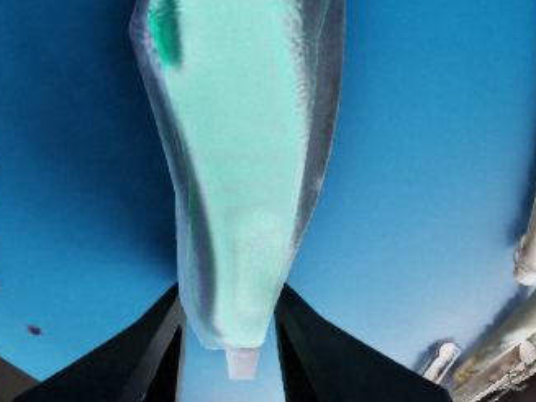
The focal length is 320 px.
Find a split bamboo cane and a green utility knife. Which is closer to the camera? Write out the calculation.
Split bamboo cane: at (446, 348), depth ≈ 16.9 cm
Green utility knife: at (225, 38), depth ≈ 5.3 cm
Compare the depths: 5.3 < 16.9
Closer: green utility knife
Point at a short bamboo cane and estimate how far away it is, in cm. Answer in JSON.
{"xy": [512, 330], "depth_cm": 14.3}
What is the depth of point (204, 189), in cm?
7.0
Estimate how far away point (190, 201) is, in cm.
7.2
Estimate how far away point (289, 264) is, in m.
0.087
